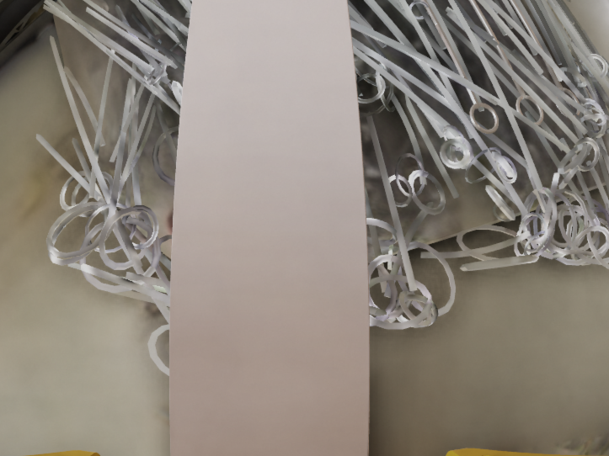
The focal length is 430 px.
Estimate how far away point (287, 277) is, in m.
0.11
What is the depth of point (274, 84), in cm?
11.9
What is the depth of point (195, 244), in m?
0.11
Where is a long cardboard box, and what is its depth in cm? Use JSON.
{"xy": [299, 394], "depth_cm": 9.9}
